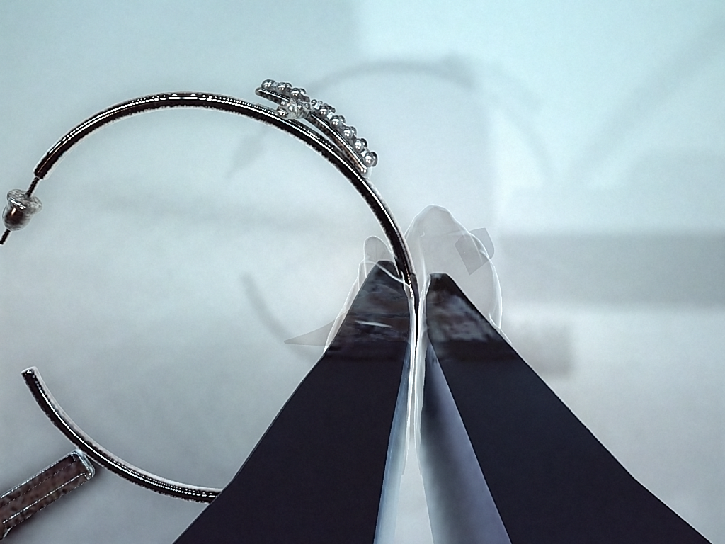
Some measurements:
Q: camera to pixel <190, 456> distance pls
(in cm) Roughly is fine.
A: Estimated at 14 cm.
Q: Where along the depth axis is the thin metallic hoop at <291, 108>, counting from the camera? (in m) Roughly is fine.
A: It's roughly 0.08 m from the lens.
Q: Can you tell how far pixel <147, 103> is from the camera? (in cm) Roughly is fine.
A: It's 9 cm away.
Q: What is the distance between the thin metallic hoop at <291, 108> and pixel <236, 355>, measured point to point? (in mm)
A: Somewhere around 64 mm.
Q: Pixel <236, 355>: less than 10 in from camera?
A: yes
